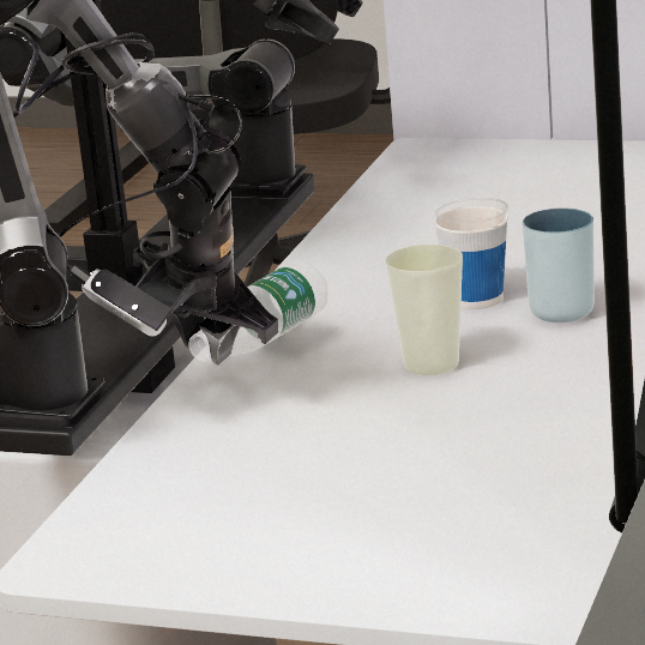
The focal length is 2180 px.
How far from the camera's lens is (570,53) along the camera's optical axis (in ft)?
8.880

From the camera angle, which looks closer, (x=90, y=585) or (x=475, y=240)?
(x=90, y=585)

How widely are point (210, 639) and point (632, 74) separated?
34.48 inches

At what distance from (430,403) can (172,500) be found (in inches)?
11.23

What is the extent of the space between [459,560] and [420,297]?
375 mm

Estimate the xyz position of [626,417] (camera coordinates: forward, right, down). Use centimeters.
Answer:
(127.2, 17.7, 5.6)

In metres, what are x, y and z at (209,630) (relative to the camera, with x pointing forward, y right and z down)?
(1.731, -0.090, 0.244)

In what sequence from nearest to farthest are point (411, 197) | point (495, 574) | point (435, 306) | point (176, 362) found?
point (495, 574)
point (435, 306)
point (176, 362)
point (411, 197)

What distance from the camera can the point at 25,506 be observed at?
7.258 ft

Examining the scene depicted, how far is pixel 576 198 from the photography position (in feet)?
8.360

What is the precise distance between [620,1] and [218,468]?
984 millimetres

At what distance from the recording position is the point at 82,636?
2.255m

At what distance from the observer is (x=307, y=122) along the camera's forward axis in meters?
3.953

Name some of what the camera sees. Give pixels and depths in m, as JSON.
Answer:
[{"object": "clear plastic inner cup", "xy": [454, 211], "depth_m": 2.280}, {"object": "teal cup", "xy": [560, 289], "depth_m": 2.183}, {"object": "light green cup", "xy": [423, 267], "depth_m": 2.133}]

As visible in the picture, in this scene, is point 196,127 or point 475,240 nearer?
point 196,127

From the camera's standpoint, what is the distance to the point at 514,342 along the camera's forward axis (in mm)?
2172

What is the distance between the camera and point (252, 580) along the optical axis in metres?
1.766

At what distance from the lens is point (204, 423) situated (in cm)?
205.6
